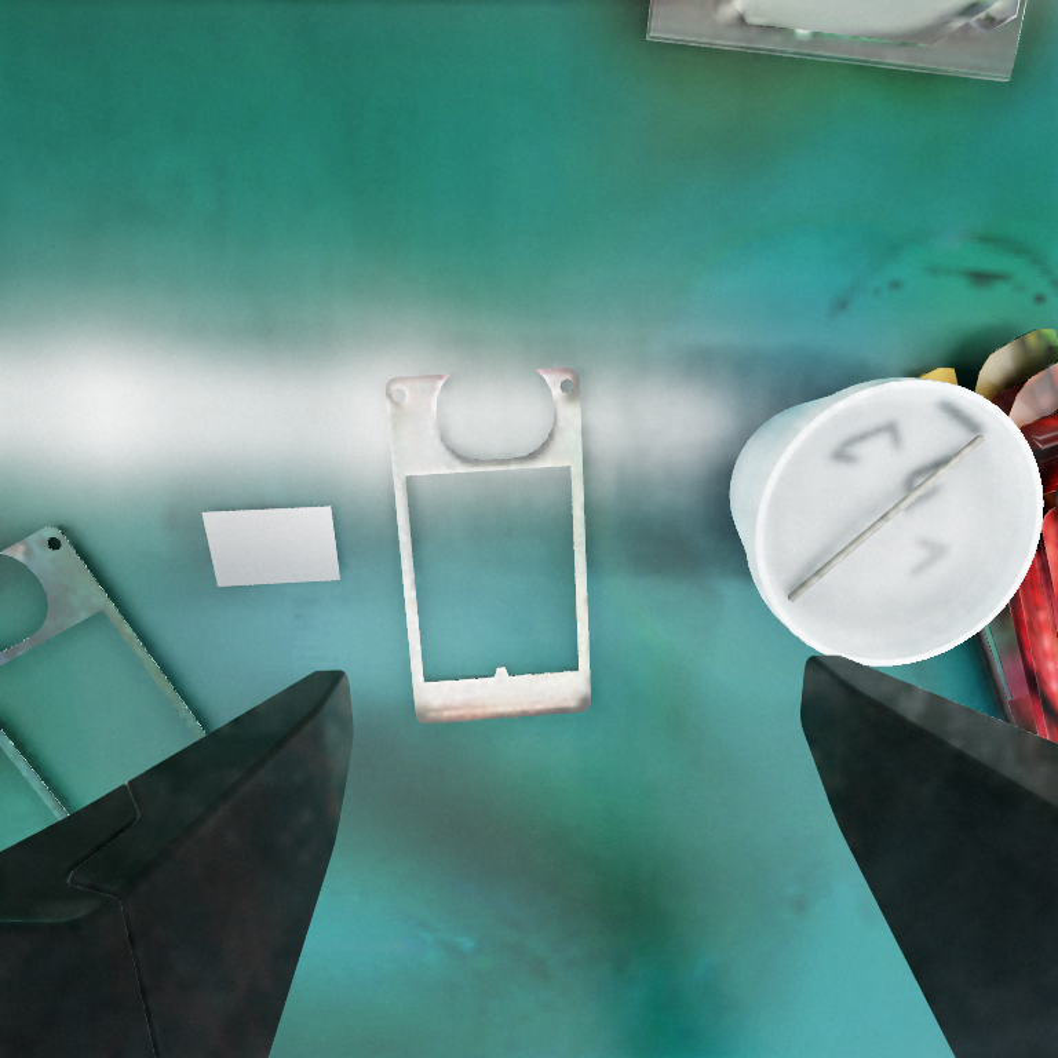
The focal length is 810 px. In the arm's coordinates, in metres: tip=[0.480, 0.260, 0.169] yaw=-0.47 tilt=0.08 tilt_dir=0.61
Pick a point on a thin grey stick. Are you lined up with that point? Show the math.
Thin grey stick: at (955, 462)
Going straight down, the gripper lands at: (528, 513)
Error right in the picture ≈ 0.092 m
Error up in the picture ≈ 0.017 m
Picture right, in the arm's axes = (cos(yaw), sin(yaw)) = (cos(-0.47), sin(-0.47)) = (0.892, -0.453)
Picture up, in the arm's axes = (-sin(yaw), cos(yaw)) = (0.453, 0.892)
Move = error right × picture right + error up × picture up = 0.092 × (0.892, -0.453) + 0.017 × (0.453, 0.892) = (0.090, -0.027) m
Goal = tip + move = (0.480, 0.260) + (0.090, -0.027) = (0.570, 0.233) m
Length of the move = √(0.090² + (-0.027)²) = 0.094 m
Lined up (within 0.02 m)? 0.094 ≥ 0.02, so no
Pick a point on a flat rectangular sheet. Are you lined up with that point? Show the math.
Flat rectangular sheet: at (270, 535)
Going straight down, the gripper lands at: (528, 513)
Error right in the picture ≈ -0.068 m
Error up in the picture ≈ -0.003 m
Picture right, in the arm's axes = (cos(yaw), sin(yaw)) = (cos(-0.47), sin(-0.47)) = (0.892, -0.453)
Picture up, in the arm's axes = (-sin(yaw), cos(yaw)) = (0.453, 0.892)
Move = error right × picture right + error up × picture up = -0.068 × (0.892, -0.453) + (-0.003) × (0.453, 0.892) = (-0.062, 0.028) m
Goal = tip + move = (0.480, 0.260) + (-0.062, 0.028) = (0.418, 0.288) m
Length of the move = √((-0.062)² + 0.028²) = 0.068 m
Lined up (within 0.02 m)? 0.068 ≥ 0.02, so no
